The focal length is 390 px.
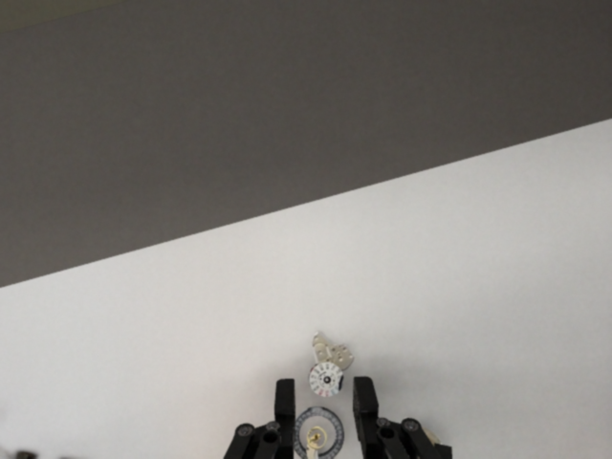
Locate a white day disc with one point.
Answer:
(321,373)

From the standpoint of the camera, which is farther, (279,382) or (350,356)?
(350,356)

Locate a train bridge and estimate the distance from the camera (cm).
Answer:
(341, 356), 19.3 cm

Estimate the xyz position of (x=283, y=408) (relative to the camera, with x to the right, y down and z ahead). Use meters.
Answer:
(-0.009, 0.071, 0.155)

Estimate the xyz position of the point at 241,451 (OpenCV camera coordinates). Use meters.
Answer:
(-0.022, 0.077, 0.136)

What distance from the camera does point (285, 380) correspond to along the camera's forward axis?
171mm

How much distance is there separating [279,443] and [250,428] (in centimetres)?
1.3

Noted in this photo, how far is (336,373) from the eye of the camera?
191mm

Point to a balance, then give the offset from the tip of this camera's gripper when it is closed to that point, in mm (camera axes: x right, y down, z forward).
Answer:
(313, 441), offset (-5, 27, 15)

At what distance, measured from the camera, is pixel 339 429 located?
0.189 m

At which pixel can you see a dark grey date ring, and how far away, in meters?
[339,432], 0.189 meters

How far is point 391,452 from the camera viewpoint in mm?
134

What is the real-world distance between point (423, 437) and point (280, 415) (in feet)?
0.178

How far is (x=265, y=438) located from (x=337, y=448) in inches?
2.37

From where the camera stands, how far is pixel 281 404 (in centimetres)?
15.7

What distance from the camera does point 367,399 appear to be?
0.159m

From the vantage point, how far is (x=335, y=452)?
0.188 meters

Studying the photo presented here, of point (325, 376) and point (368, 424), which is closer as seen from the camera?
point (368, 424)

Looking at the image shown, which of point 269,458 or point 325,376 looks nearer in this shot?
point 269,458

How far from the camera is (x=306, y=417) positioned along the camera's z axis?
0.622 ft

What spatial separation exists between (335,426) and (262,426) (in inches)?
2.10
